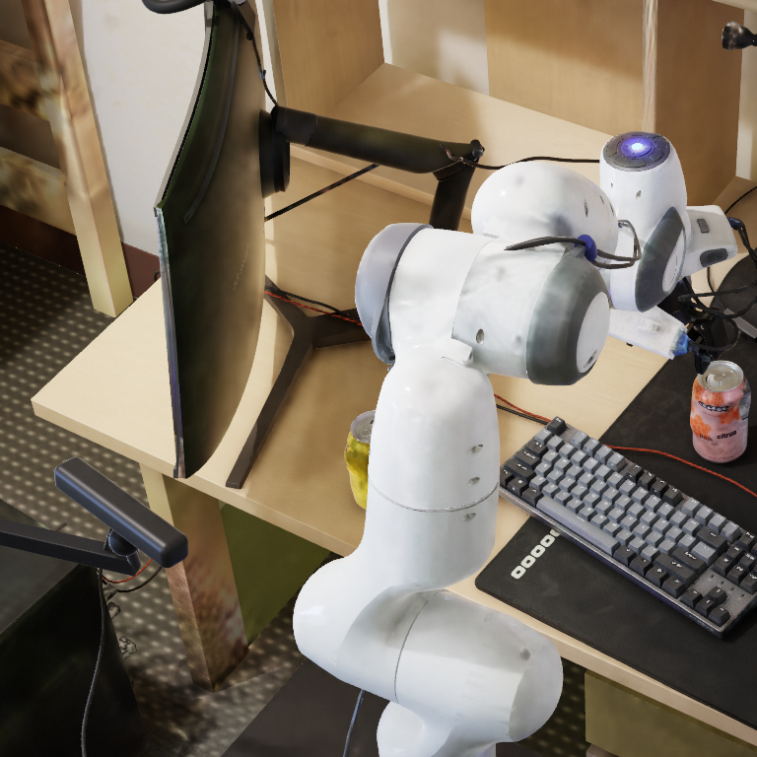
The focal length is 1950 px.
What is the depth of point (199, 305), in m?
2.099
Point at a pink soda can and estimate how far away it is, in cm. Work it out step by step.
Position in the image: (718, 405)
Endpoints: (715, 462), (724, 360)
Size in pixels = √((724 - 715)² + (462 - 360)²) = 102 px
Actual size ≈ 12.6 cm
Distance from the camera = focal length × actual size / size in pixels = 1950 × 12.6 / 102 = 240.9 cm
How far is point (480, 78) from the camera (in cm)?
296.1
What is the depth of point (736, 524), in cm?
224.5
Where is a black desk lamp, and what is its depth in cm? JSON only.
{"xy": [737, 36], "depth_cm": 219.4}
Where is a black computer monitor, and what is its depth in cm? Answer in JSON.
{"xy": [225, 199], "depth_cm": 210.9}
